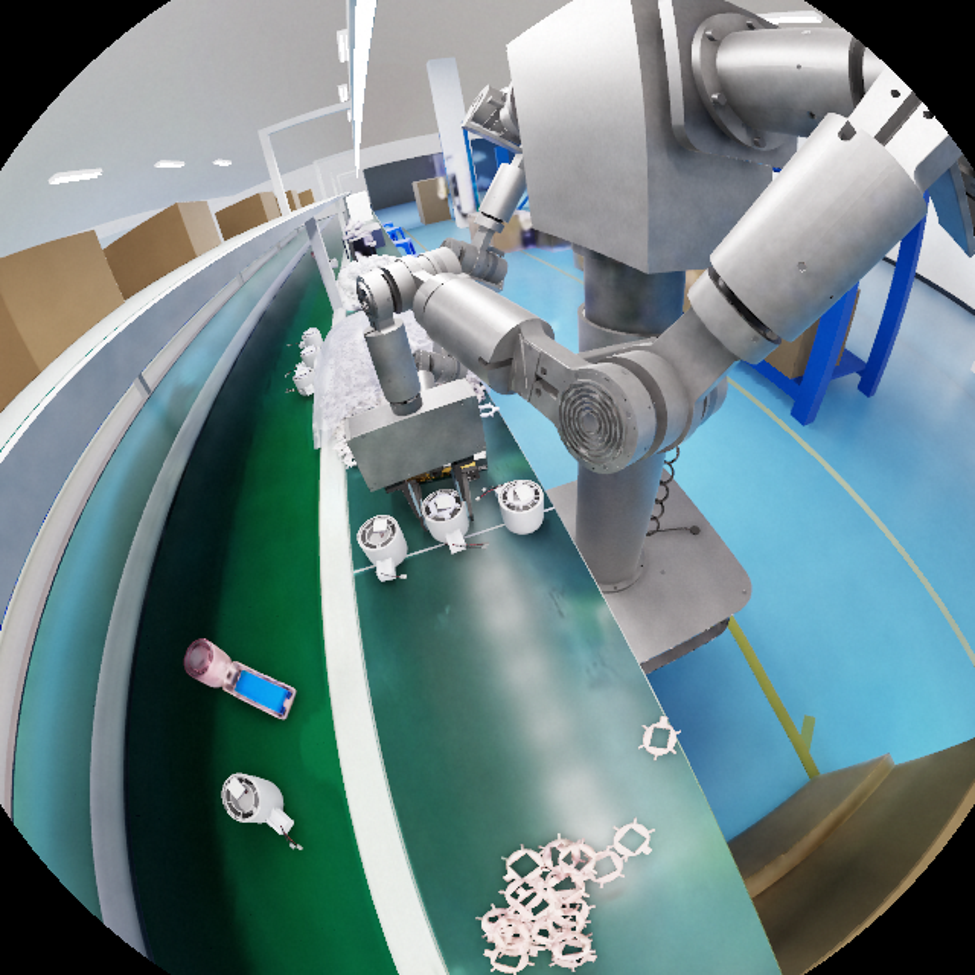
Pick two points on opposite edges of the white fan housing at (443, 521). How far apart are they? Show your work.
True size ≈ 5.5 cm
Opposite edges: (428, 527), (465, 514)
Size in pixels = √((465 − 428)² + (527 − 514)²) = 39 px
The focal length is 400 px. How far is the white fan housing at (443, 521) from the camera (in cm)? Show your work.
Depth = focal length × true size ÷ size in pixels = 400 × 5.5 ÷ 39 = 56.4 cm
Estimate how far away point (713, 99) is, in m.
0.159
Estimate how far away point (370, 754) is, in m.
0.378
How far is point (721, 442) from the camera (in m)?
1.703
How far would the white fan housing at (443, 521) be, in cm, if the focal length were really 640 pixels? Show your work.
Depth = focal length × true size ÷ size in pixels = 640 × 5.5 ÷ 39 = 90.3 cm
